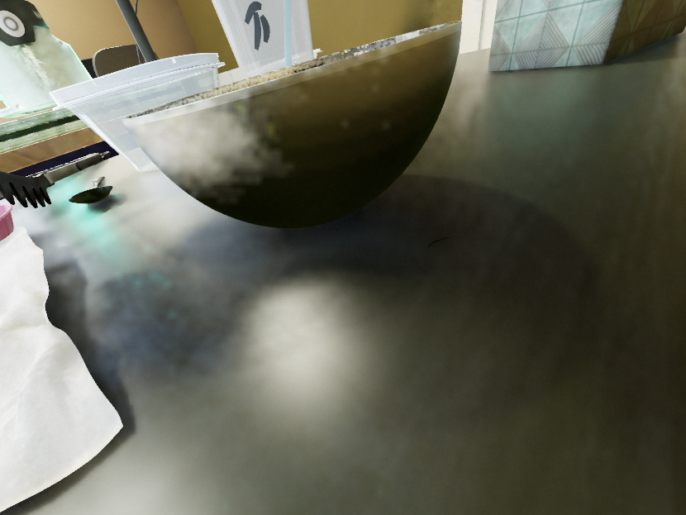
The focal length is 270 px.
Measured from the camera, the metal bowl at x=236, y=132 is 6.0 centimetres away.
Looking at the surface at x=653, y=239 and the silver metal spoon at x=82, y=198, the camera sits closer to the surface at x=653, y=239.
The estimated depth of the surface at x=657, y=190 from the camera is 10.6 centimetres.
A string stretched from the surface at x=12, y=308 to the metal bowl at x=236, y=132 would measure 12.0 centimetres.
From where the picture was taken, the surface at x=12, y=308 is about 9.0 centimetres away.
